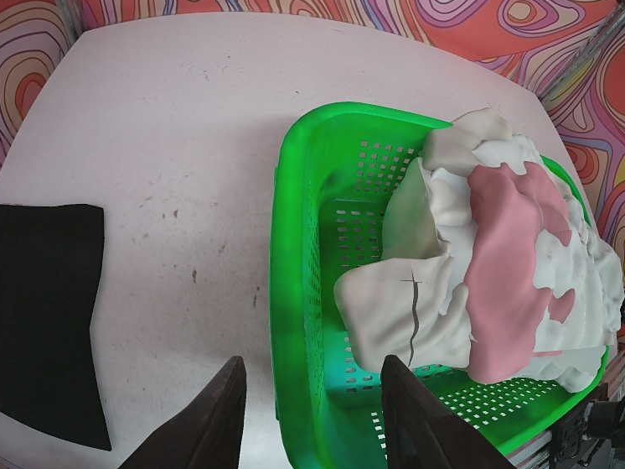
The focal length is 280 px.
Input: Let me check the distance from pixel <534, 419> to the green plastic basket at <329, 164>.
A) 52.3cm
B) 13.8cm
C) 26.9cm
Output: C
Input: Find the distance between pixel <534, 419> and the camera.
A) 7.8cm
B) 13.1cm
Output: B
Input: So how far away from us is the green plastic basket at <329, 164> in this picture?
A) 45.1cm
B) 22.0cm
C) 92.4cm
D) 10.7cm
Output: B
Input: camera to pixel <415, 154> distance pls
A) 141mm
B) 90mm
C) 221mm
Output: C
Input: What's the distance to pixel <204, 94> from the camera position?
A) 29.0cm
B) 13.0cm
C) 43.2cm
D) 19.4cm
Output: A
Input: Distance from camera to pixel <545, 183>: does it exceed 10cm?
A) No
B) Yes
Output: B
